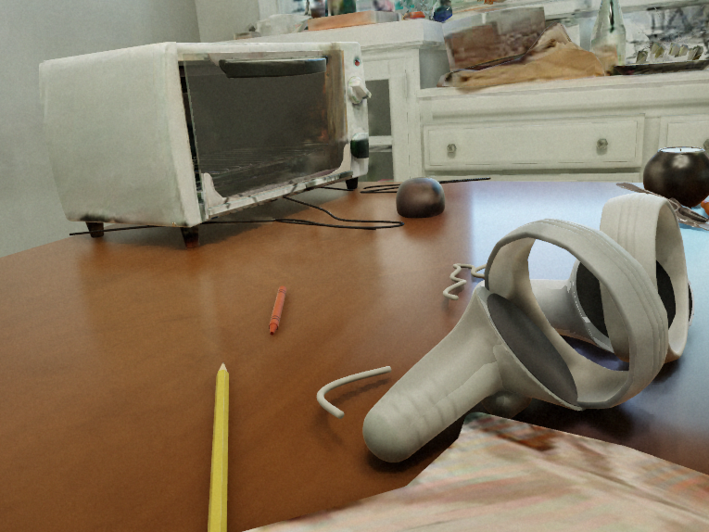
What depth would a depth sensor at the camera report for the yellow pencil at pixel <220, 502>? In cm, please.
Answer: approximately 24.1 cm
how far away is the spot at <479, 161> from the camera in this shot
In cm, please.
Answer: approximately 188.2 cm
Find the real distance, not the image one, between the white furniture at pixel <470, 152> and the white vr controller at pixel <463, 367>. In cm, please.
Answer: approximately 169.3 cm
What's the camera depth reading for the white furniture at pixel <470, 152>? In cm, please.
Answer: approximately 188.4 cm
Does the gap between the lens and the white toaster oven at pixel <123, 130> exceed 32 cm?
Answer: yes
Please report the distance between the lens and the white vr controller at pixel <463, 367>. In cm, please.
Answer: approximately 26.9 cm
